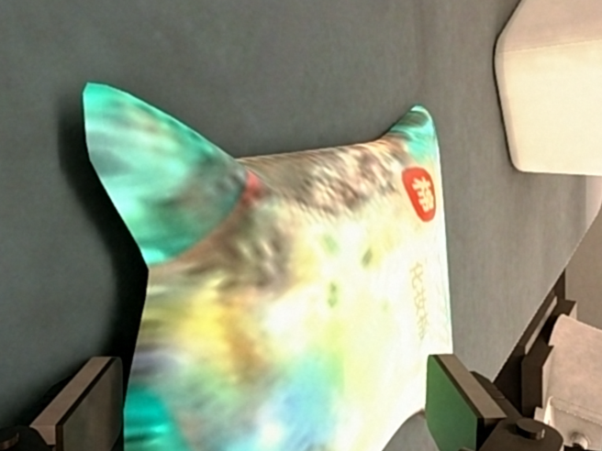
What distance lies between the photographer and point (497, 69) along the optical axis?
37.3 cm

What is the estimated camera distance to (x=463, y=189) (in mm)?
350

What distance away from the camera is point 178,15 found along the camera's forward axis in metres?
0.151

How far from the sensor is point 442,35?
0.301 metres

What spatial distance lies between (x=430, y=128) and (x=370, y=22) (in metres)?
0.067

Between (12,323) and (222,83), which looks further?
(222,83)

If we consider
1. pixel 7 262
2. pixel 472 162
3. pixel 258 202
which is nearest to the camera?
pixel 7 262

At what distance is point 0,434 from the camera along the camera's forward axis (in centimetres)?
9.8

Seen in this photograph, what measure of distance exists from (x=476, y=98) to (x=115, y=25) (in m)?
0.286

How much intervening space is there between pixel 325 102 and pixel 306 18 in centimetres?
3.5

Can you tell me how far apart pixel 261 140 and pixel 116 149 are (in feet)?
0.244

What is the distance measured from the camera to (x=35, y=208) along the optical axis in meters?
0.126

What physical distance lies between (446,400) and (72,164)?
11.3cm

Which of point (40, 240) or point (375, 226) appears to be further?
point (375, 226)

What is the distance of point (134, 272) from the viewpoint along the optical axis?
0.150 meters

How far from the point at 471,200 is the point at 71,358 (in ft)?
0.972

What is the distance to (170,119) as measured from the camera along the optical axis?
0.125m

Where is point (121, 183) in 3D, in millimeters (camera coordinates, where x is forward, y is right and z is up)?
(122, -43, 10)

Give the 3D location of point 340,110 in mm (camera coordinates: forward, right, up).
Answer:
(224, 18, 53)

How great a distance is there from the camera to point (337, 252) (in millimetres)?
171

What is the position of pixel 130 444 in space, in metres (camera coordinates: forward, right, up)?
(0.129, -0.042, -0.053)

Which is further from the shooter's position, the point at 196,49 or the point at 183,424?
the point at 196,49

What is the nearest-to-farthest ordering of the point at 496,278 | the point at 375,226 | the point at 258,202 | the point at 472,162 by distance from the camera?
the point at 258,202, the point at 375,226, the point at 472,162, the point at 496,278
